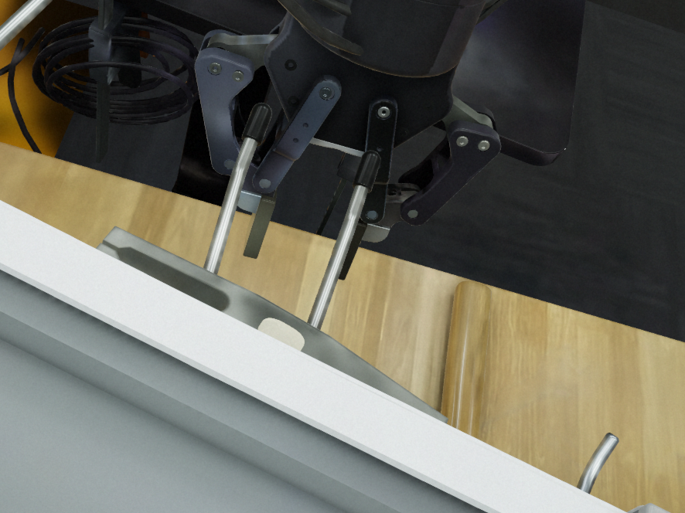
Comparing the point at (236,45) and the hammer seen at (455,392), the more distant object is the hammer seen at (455,392).
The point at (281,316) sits 0.233 meters from the camera.
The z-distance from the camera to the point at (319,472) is 0.154 meters.
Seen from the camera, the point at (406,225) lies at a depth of 1.652 meters.
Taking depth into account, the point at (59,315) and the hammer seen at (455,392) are 0.478 meters apart.
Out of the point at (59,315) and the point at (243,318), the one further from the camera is the point at (243,318).
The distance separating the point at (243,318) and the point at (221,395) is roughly 0.075 meters.
